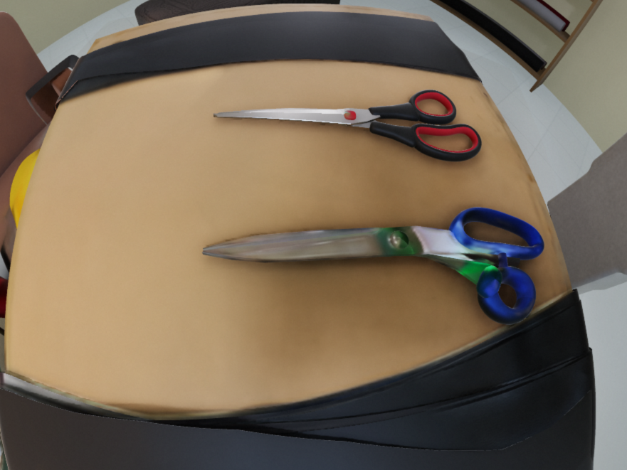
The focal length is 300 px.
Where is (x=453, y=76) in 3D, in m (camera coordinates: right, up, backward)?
(0.161, 0.183, -0.283)

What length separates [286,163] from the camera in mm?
212

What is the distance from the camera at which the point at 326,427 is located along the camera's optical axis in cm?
14.2

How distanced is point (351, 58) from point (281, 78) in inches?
3.14

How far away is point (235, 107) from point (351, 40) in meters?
0.161

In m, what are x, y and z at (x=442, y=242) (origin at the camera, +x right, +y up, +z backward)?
(0.086, -0.004, -0.186)

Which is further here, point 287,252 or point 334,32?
point 334,32

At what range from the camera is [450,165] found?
0.229 meters

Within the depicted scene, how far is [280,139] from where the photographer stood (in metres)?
0.220

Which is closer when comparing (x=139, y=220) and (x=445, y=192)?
(x=139, y=220)

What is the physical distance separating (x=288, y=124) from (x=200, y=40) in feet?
0.554

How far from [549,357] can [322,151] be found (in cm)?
24.3

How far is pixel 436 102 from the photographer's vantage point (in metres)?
0.258

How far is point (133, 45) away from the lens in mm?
263

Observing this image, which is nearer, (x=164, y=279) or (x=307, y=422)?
(x=307, y=422)

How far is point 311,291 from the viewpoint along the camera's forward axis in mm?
179

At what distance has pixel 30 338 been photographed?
142 mm

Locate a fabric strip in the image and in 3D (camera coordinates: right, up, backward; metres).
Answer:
[178, 45], at (-0.146, 0.212, -0.261)
